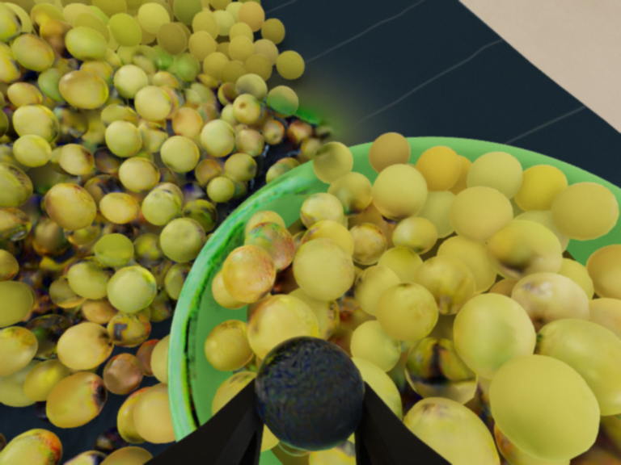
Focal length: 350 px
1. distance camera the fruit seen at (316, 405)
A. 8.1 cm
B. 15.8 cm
A
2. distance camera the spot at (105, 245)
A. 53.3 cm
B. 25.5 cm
B
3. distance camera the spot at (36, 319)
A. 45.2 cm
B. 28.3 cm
B
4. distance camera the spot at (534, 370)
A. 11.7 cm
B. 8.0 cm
A
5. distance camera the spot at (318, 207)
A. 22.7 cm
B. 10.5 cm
A
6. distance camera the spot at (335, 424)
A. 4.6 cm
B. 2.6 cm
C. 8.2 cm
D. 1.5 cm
C
